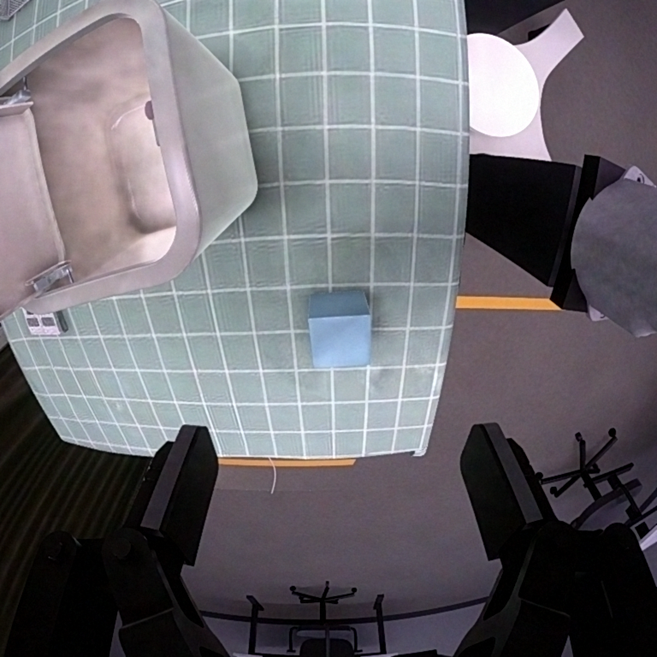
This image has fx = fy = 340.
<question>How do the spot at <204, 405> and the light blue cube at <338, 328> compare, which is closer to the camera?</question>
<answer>the light blue cube at <338, 328></answer>
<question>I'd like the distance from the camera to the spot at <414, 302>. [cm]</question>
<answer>approx. 32.4 centimetres</answer>
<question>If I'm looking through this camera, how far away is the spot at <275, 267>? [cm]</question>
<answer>approx. 30.4 centimetres</answer>
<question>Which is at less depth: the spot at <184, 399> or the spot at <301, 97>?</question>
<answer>the spot at <301, 97></answer>
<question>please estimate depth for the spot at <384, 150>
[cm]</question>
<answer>approx. 25.4 centimetres</answer>
